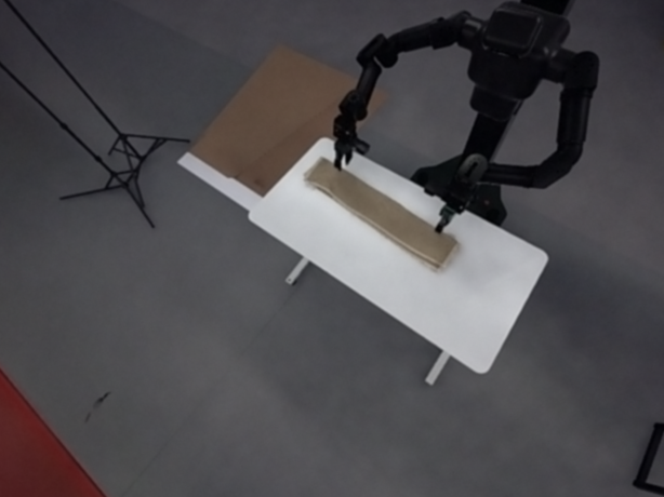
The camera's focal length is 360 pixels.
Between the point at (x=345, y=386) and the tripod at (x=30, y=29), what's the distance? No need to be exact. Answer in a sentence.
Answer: The tripod at (x=30, y=29) lies at a distance from the point at (x=345, y=386) of about 8 ft.
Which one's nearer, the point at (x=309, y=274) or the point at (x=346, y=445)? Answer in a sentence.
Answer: The nearer to the camera, of the point at (x=309, y=274) and the point at (x=346, y=445), is the point at (x=346, y=445).
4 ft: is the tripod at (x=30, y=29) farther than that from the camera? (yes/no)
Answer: yes
